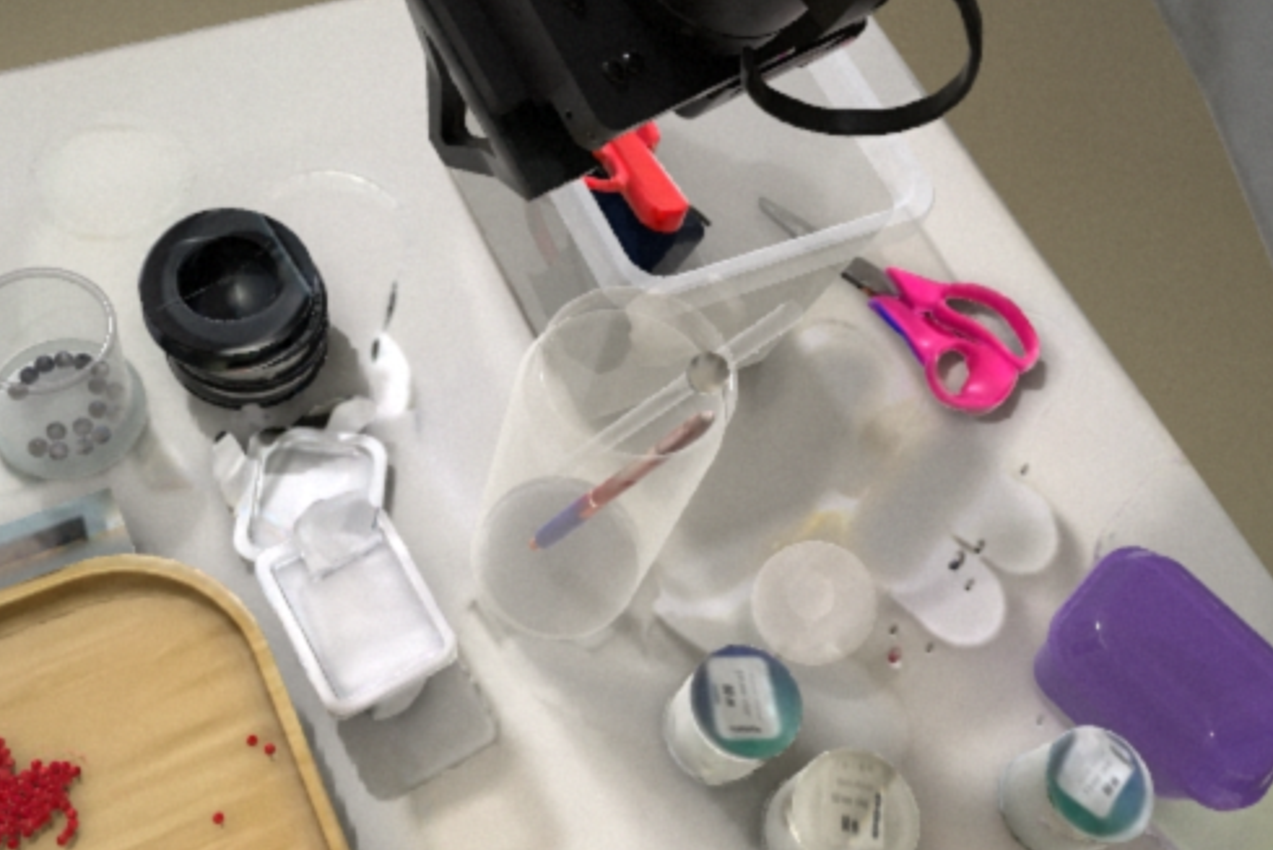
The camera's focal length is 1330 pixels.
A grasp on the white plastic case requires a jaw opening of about 2.3 inches.
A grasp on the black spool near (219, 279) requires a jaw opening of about 2.9 inches.
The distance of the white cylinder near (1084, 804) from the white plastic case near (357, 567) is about 12.5 inches.
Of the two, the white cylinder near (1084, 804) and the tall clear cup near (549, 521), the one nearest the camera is the tall clear cup.
